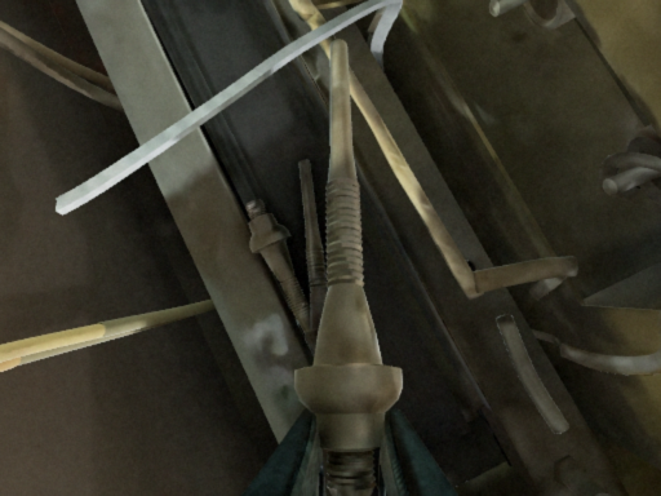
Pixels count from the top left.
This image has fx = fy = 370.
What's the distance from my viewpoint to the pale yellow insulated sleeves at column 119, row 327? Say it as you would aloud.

one hundred eighty millimetres

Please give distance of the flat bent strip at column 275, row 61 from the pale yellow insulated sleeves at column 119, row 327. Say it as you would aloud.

one hundred forty-seven millimetres

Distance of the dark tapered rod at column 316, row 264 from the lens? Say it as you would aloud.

two hundred eight millimetres

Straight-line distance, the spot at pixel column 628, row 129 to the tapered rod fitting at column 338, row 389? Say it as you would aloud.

two hundred fifty-nine millimetres

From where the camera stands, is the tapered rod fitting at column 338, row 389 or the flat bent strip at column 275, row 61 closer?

the tapered rod fitting

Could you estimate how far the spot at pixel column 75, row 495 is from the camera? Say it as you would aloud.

one hundred fifty-three millimetres

